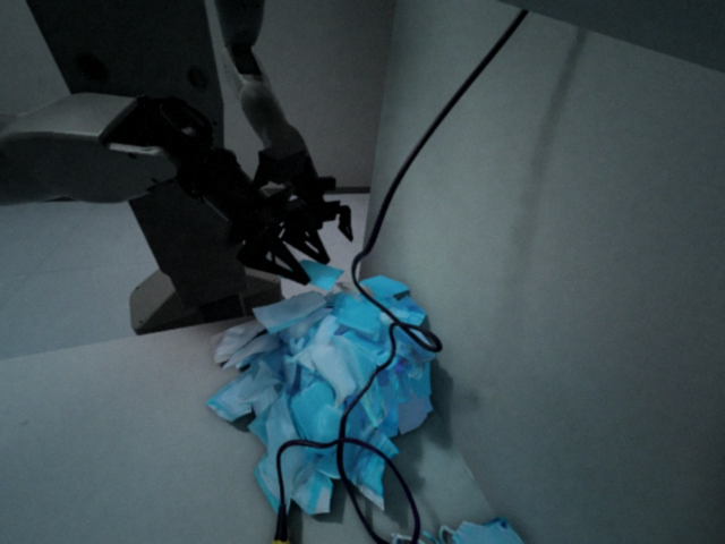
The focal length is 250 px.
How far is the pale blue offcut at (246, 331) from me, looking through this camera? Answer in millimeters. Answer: Roughly 384 mm from the viewpoint.
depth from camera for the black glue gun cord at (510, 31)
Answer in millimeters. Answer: Depth: 139 mm.
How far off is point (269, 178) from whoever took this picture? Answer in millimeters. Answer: 241 mm.
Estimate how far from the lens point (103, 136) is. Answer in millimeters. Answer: 254 mm from the camera.
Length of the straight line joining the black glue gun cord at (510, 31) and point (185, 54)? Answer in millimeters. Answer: The distance is about 448 mm.
